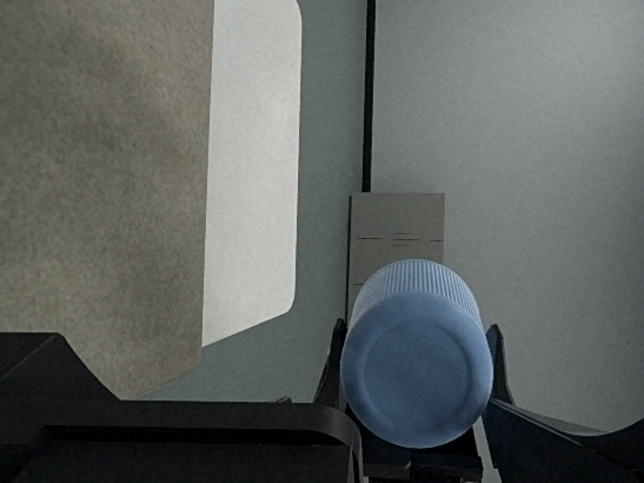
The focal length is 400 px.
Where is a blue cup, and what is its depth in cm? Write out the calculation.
Position in the image: (415, 338)
Endpoints: (340, 372), (484, 336)
Size in pixels = sqrt((484 - 340)**2 + (372 - 336)**2) = 148 px
Actual size ~ 5.5 cm
Distance = focal length * actual size / size in pixels = 400 * 5.5 / 148 = 14.9 cm
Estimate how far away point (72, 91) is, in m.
0.295
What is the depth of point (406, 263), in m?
0.244
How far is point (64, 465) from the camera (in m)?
0.036
